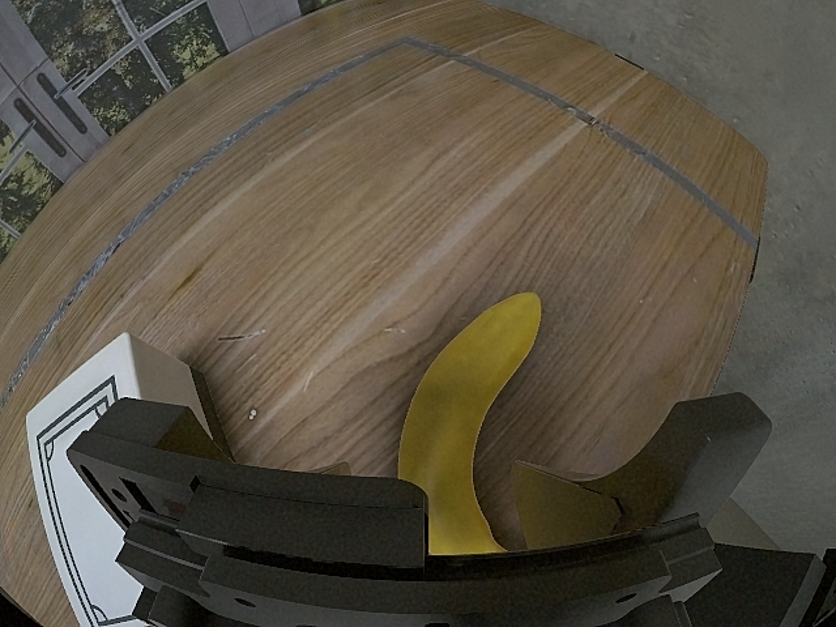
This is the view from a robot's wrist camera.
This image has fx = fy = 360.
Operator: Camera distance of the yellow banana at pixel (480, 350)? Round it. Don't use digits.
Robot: Eighteen centimetres.
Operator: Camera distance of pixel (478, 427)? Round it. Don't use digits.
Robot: Eighteen centimetres.
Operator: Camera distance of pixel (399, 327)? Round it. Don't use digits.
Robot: Twenty-three centimetres.
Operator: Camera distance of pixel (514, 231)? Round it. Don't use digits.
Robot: Twenty-five centimetres.
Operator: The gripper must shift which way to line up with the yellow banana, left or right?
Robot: Right.
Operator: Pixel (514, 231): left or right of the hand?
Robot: Right.
